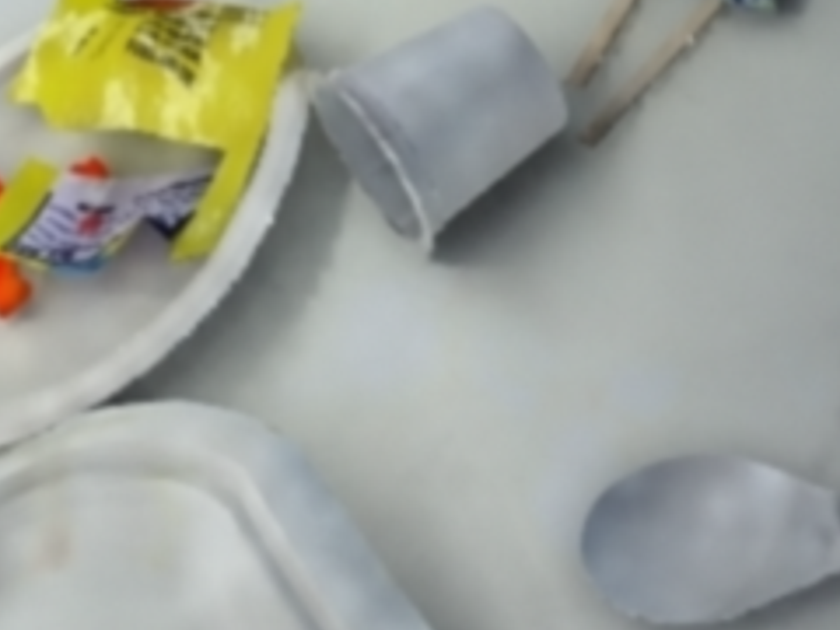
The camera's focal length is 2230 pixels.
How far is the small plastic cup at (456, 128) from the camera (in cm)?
51.2
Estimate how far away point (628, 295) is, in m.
0.48
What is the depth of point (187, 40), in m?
0.59
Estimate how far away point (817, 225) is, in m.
0.47
